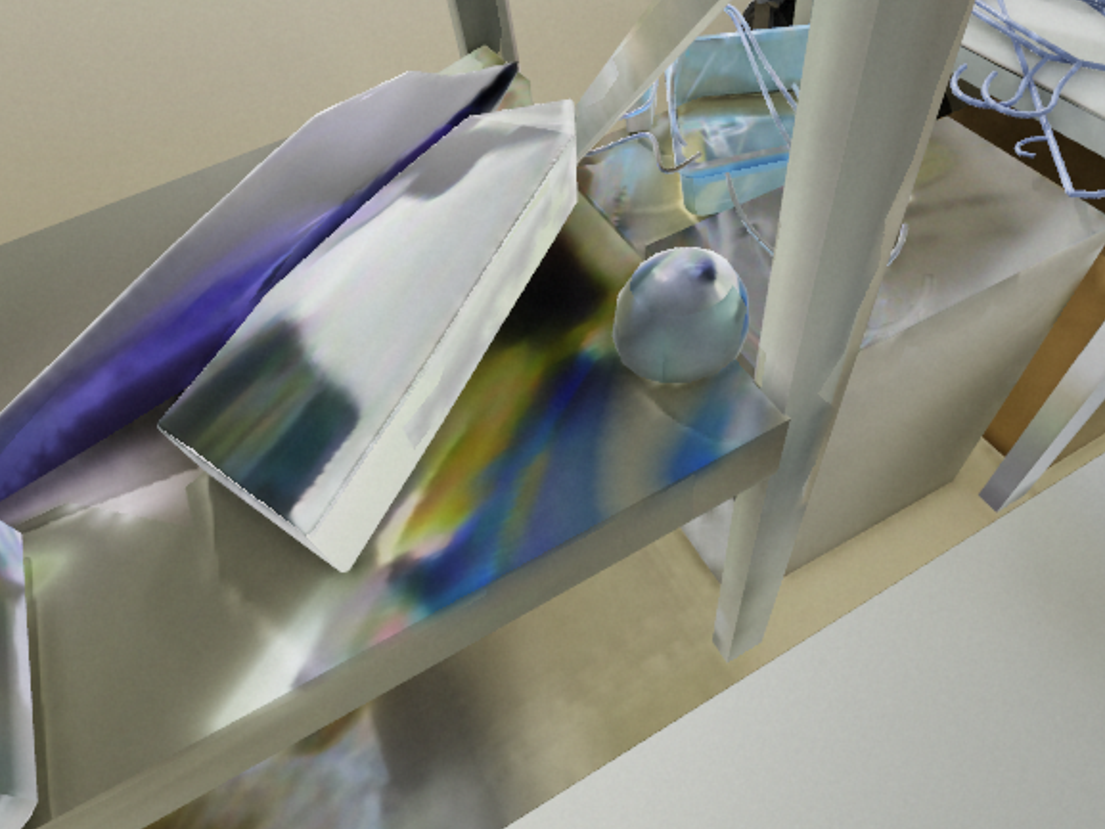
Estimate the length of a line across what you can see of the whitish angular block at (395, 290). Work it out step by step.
Physical span ≈ 12.7 cm
Edge pixels: (326, 239), (482, 356)
Span in the image = sqrt((482 - 326)^2 + (356 - 239)^2) = 195 px
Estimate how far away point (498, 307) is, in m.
0.442
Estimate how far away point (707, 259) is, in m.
0.420
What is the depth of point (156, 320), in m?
0.465
